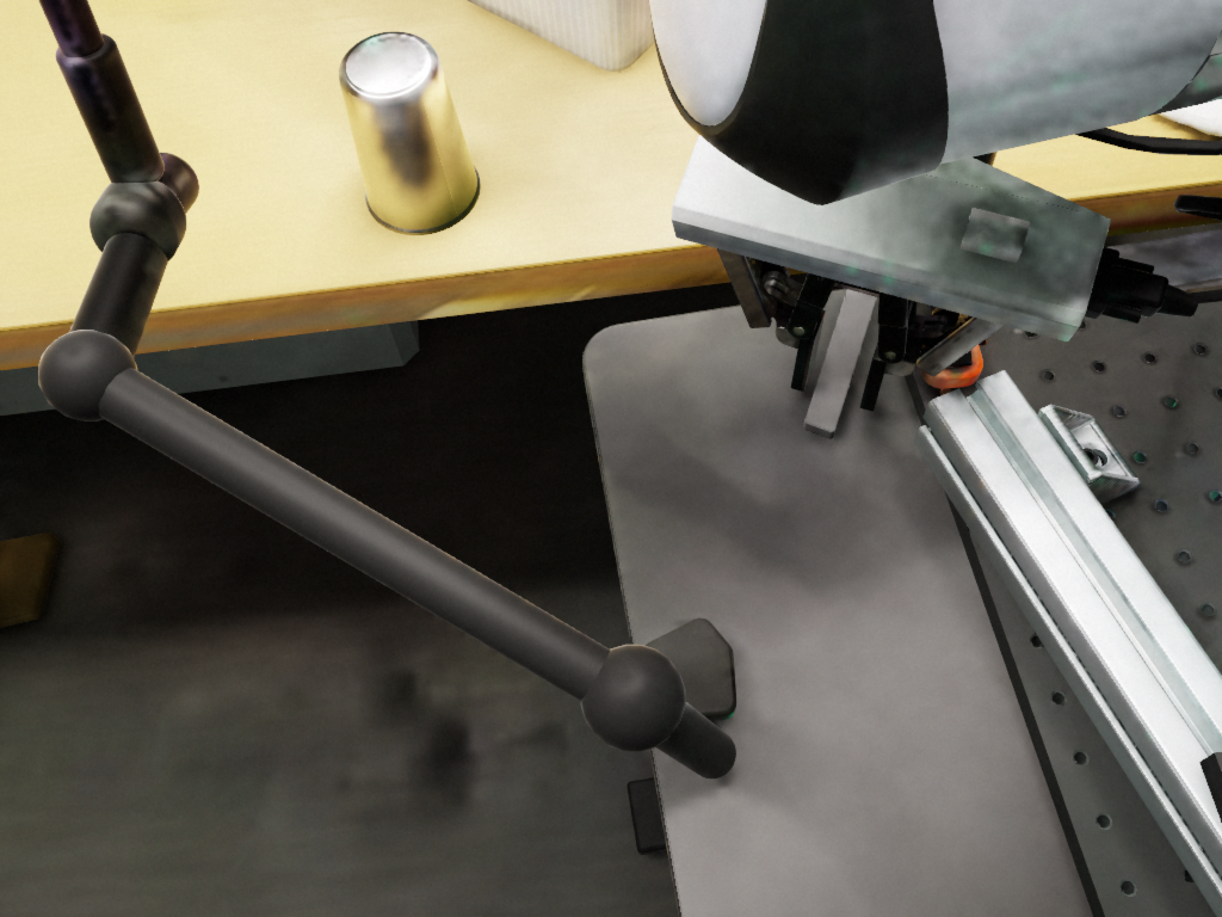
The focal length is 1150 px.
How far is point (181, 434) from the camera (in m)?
0.388
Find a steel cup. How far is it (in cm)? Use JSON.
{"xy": [429, 178], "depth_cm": 60.4}
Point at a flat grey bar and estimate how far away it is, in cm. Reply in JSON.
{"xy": [825, 399], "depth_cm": 56.0}
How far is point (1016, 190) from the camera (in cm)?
36.6
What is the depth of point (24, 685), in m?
1.295
